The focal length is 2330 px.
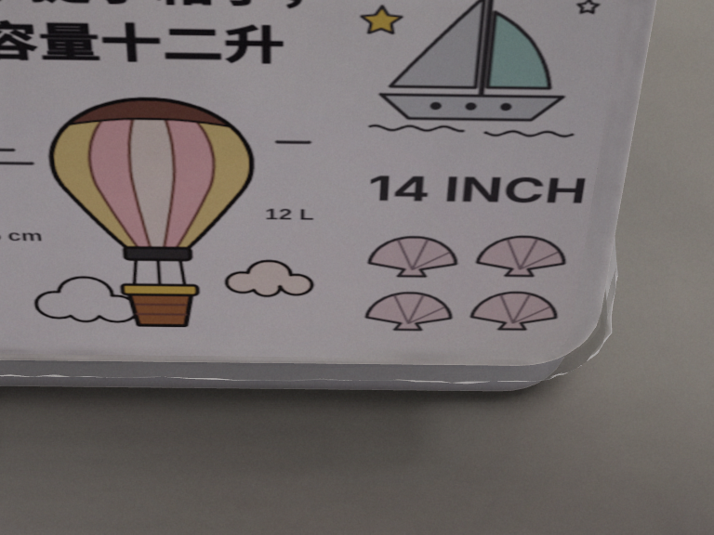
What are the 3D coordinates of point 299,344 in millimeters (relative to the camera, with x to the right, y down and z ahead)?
(-22, 30, 902)

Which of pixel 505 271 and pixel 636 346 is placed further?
pixel 636 346

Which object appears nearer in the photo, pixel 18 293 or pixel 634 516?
pixel 18 293

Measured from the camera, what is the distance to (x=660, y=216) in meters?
1.09

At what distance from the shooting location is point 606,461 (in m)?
0.97

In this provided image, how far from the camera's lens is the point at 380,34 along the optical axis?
2.524ft

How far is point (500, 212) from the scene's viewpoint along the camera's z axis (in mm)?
841

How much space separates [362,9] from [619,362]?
12.12 inches

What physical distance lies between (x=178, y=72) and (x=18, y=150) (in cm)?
7.0

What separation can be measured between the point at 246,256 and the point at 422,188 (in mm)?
75

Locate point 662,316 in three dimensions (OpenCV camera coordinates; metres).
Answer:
(0.136, 0.022, 1.041)

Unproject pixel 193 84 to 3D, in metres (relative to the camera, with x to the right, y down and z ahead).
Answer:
(-0.055, -0.062, 0.787)

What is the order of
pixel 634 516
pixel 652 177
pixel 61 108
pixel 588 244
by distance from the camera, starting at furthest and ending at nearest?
1. pixel 652 177
2. pixel 634 516
3. pixel 588 244
4. pixel 61 108

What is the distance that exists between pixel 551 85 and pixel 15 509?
0.991 ft

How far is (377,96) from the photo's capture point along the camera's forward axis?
2.600ft

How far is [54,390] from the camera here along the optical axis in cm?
99.6

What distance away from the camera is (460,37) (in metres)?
0.77

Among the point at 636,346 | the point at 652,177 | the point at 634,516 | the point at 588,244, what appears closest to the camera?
the point at 588,244

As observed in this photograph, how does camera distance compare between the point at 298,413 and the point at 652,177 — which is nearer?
the point at 298,413

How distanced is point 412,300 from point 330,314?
0.105 feet

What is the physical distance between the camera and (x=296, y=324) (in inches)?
35.12

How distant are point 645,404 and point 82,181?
0.965ft

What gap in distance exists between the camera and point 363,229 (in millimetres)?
848
